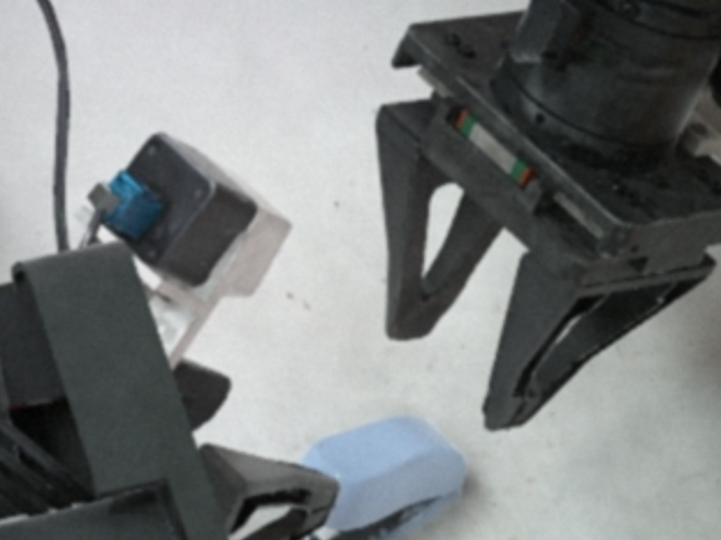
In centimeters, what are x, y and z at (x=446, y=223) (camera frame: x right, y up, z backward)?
(2.8, 1.5, -198.1)

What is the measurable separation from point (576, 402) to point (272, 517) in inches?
4.28

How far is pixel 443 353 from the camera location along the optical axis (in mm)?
1942

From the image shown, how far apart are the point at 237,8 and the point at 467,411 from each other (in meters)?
0.198

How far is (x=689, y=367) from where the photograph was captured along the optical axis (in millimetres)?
1939

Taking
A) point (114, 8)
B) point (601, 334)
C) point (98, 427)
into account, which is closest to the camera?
point (98, 427)

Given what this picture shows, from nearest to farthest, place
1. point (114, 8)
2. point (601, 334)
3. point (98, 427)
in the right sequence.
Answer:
point (98, 427), point (601, 334), point (114, 8)

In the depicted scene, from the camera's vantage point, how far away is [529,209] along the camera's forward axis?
1.757 m

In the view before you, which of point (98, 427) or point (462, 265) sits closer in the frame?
point (98, 427)

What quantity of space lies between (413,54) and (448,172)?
1.46 inches

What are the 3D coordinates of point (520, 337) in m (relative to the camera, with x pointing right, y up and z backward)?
(0.047, -0.020, -1.780)

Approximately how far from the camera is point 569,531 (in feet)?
6.205

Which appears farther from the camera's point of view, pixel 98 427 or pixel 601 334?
pixel 601 334

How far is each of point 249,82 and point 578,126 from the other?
28.9cm

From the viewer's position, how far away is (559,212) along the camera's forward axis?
1.764m

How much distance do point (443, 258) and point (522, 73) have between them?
9.6 centimetres

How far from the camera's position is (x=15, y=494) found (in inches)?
55.28

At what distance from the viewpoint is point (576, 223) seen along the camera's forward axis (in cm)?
176.2

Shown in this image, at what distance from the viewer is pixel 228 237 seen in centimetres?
173.1

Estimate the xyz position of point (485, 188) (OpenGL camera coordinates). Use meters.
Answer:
(0.037, 0.024, -1.768)

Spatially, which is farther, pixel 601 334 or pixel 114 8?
pixel 114 8

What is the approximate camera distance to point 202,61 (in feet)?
6.666
